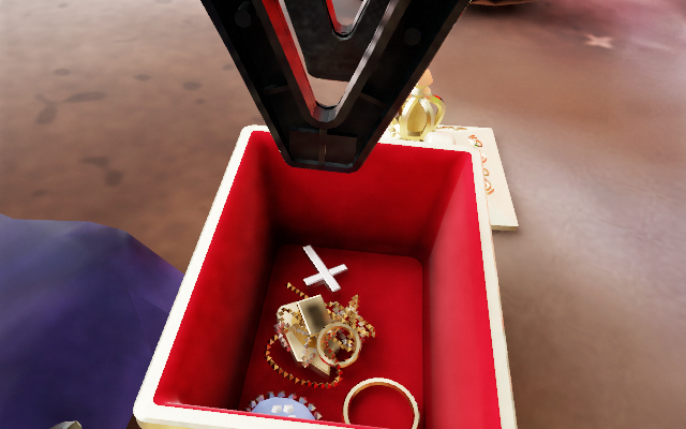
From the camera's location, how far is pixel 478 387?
0.362 ft

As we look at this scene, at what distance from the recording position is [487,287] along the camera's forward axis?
123 millimetres

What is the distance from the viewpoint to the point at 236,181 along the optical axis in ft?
0.475

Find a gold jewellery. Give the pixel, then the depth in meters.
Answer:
(315, 308), 0.148 meters

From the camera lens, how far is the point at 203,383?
0.119 metres

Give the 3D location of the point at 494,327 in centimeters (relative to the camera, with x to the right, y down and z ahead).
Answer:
(3.1, 2.3, 11.6)

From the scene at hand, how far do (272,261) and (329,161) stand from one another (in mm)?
72

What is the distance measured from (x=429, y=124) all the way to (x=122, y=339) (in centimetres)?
15.8

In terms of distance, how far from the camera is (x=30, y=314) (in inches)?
5.55

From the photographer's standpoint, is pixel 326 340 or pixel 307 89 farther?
pixel 326 340

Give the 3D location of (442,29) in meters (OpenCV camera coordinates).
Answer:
(0.015, -0.027, 0.084)

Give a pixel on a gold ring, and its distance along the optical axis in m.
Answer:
(345,417), 0.135 m

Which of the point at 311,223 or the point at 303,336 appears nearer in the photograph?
the point at 303,336

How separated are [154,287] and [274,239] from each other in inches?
1.50

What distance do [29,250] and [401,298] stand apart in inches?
4.12

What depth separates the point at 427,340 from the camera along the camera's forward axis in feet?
0.504

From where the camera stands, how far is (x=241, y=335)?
5.75 inches

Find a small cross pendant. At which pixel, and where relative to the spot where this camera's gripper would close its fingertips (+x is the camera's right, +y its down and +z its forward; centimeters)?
(331,286), offset (-0.3, -2.0, 7.0)

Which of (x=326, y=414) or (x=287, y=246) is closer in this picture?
(x=326, y=414)

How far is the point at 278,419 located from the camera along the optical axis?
0.099 metres
